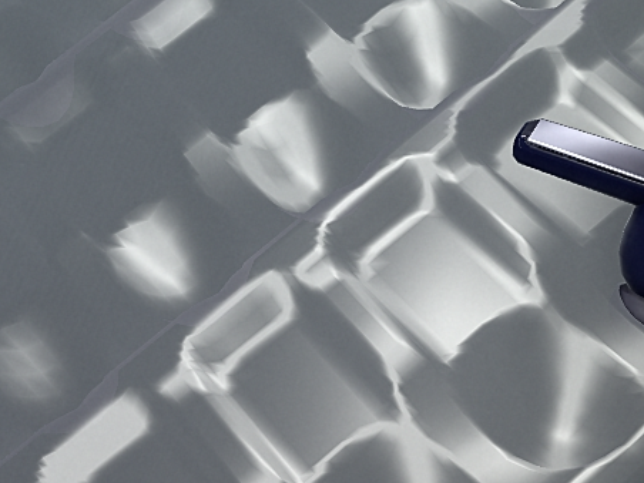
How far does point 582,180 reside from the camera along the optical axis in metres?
0.17

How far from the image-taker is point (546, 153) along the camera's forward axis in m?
0.17

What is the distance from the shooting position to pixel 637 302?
0.17 m

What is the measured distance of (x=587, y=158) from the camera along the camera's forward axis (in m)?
0.17

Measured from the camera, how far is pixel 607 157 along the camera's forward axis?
0.17 m

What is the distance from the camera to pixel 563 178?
17.1cm

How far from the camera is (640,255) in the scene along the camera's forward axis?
0.16 metres

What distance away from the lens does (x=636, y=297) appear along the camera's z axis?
0.548 ft
